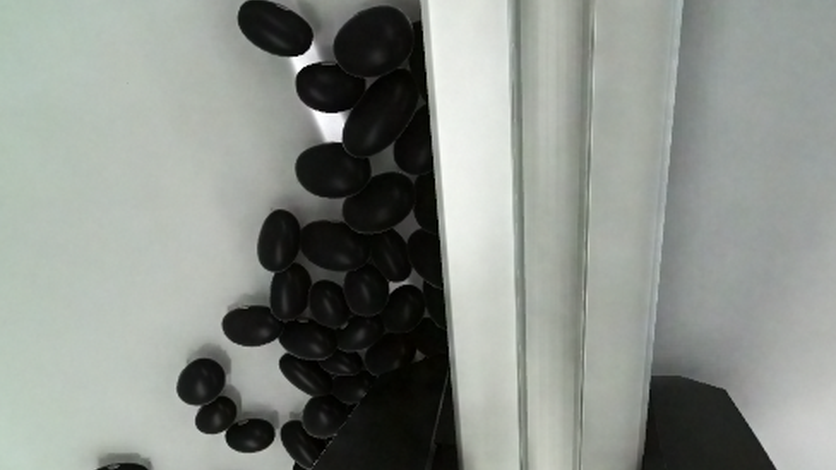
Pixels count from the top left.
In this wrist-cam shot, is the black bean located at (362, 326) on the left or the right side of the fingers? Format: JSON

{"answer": "left"}

